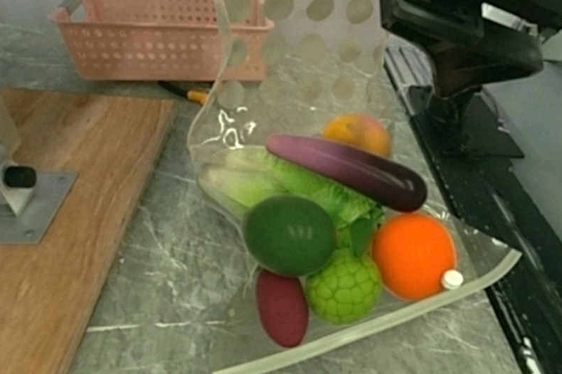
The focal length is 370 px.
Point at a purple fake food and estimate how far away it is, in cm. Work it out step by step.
Pixel: (401, 179)
Opposite edges: (280, 133), (426, 200)
Span in the image = √((426 − 280)² + (200 − 133)²) = 161 px
True span ≈ 14.7 cm
Distance = focal length × true span / span in the image = 370 × 14.7 / 161 = 33.8 cm
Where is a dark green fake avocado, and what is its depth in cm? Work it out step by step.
Pixel: (302, 236)
Opposite edges: (249, 255), (329, 215)
Span in the image = √((329 − 249)² + (255 − 215)²) = 89 px
True span ≈ 7.2 cm
Distance = focal length × true span / span in the image = 370 × 7.2 / 89 = 29.9 cm
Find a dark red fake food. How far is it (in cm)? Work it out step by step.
Pixel: (276, 309)
Opposite edges: (257, 308), (309, 308)
Span in the image = 309 − 257 = 52 px
True span ≈ 4.2 cm
Distance = focal length × true span / span in the image = 370 × 4.2 / 52 = 29.9 cm
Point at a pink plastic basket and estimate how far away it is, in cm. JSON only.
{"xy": [194, 52], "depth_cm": 55.0}
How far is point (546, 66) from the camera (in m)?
0.873
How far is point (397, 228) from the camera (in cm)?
32.4
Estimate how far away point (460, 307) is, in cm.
37.4
